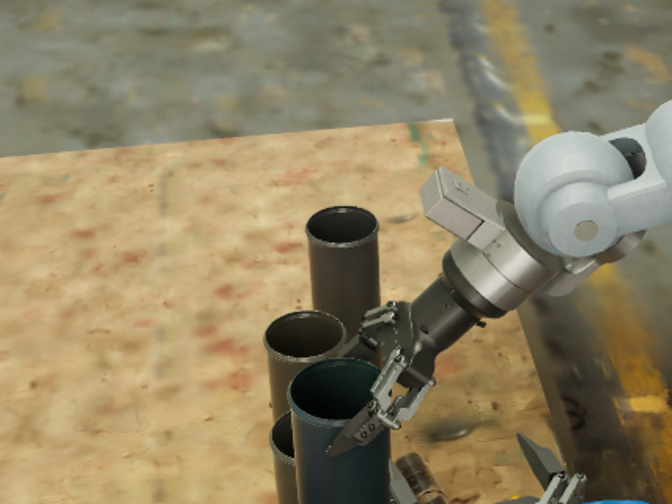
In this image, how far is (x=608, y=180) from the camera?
108.1 cm

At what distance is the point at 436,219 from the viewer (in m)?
1.10

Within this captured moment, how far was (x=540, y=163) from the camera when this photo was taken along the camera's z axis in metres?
1.10

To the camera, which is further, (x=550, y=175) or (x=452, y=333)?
(x=452, y=333)

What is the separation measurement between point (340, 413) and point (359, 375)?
4.9cm

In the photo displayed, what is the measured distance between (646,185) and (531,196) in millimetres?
87

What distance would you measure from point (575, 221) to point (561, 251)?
3.1 centimetres

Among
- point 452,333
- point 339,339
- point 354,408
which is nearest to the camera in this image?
point 452,333

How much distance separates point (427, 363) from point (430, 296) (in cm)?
5.4

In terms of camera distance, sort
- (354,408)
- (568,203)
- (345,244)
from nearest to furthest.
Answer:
(568,203), (354,408), (345,244)

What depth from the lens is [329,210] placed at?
1.74 metres

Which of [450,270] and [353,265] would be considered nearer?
[450,270]

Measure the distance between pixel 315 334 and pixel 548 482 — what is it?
0.56 meters

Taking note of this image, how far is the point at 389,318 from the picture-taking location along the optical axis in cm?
120.7

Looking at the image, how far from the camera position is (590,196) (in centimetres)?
107.3

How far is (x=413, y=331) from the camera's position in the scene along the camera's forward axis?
116.9cm

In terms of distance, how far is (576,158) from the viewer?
1.08 metres

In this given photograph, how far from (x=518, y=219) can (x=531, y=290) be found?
6.2 centimetres

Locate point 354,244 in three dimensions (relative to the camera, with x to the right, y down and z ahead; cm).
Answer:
(2.2, -0.8, 166.6)

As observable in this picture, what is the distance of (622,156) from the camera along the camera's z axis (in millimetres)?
1111

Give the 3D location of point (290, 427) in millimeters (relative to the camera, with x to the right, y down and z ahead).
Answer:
(-45, 175, 1430)

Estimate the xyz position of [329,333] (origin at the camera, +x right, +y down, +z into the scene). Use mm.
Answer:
(-7, 88, 1564)

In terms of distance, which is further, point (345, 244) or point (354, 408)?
point (345, 244)
